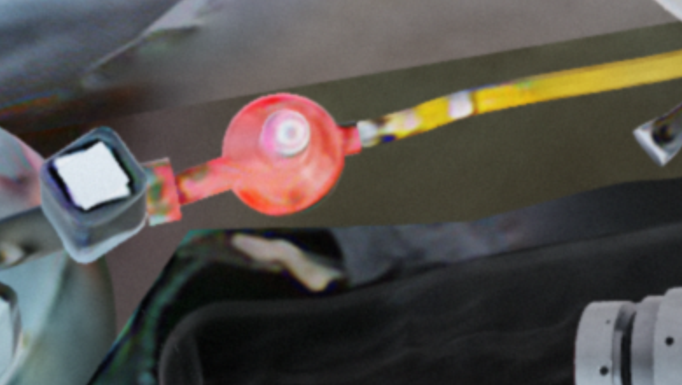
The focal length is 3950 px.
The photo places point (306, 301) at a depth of 8.3 feet.
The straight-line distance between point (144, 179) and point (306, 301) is 0.6 feet.
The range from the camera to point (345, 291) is 8.3 feet.
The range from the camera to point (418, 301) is 8.5 feet.
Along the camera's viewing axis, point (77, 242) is 8.0 feet out.
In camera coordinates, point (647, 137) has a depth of 7.5 feet.
